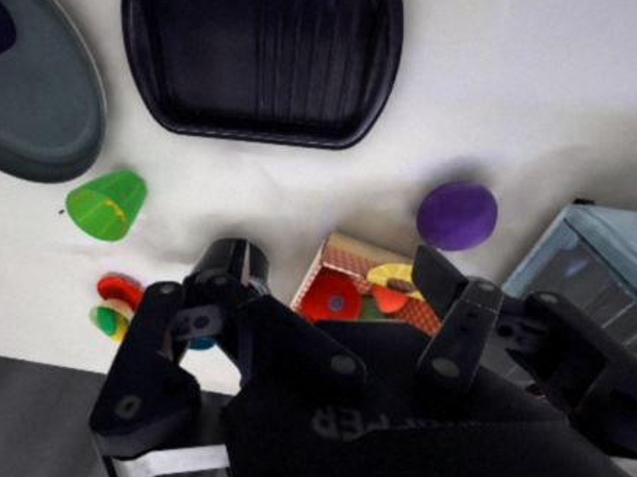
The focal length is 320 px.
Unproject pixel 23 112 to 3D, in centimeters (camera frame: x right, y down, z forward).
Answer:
(-36.7, -15.7, 34.4)

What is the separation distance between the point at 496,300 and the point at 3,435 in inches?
64.50

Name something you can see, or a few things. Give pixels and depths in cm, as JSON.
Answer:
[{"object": "purple oval toy", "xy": [451, 228], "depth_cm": 36.0}, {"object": "green cup", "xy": [129, 202], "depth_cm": 35.7}]

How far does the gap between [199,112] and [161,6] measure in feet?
0.325

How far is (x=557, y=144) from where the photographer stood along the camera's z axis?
370 millimetres

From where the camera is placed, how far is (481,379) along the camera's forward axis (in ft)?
0.297

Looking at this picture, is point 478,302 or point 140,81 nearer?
point 478,302

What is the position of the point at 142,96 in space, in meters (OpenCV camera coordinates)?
(-0.186, -0.149, 0.310)

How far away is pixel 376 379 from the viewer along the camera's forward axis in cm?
8.4

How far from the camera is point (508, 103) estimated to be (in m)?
0.346

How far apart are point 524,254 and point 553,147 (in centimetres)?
14.6

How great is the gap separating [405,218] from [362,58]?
19.7cm

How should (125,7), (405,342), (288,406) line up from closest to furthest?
(288,406) < (405,342) < (125,7)

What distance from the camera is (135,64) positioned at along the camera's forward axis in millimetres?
292

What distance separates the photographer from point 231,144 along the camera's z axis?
0.373 m

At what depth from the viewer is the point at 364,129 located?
33.1 centimetres

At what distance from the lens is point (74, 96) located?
333 mm
